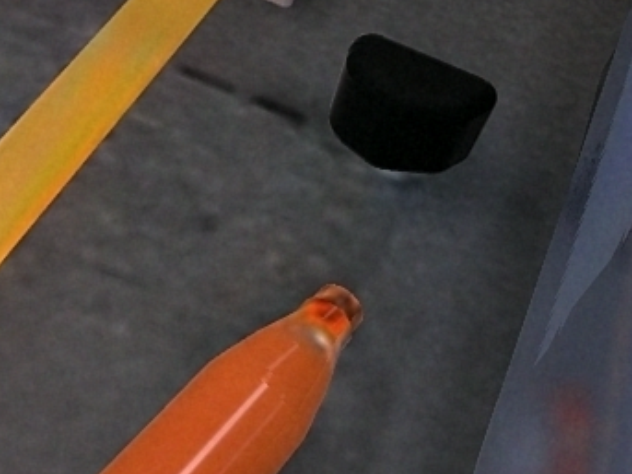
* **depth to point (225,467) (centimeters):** 45.5
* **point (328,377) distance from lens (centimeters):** 51.0
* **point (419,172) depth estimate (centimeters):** 63.6
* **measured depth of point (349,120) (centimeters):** 61.9
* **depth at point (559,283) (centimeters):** 38.4
